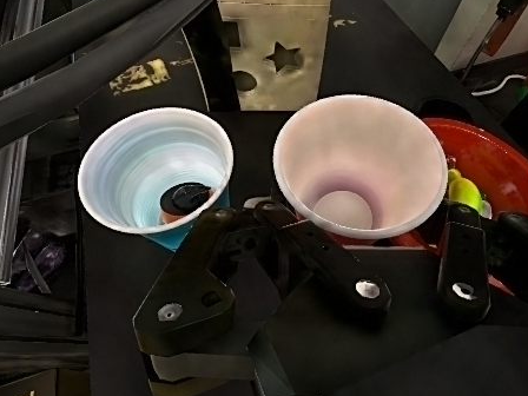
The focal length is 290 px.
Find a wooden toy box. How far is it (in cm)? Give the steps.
Pixel: (296, 53)
Edge pixels: (194, 63), (321, 67)
Size in the image = √((321 - 194)² + (67 - 63)²) = 127 px
Actual size ≈ 13.6 cm
Distance = focal length × actual size / size in the image = 290 × 13.6 / 127 = 31.1 cm
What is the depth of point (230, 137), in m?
0.352
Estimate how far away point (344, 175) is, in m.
0.202
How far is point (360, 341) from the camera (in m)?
0.068
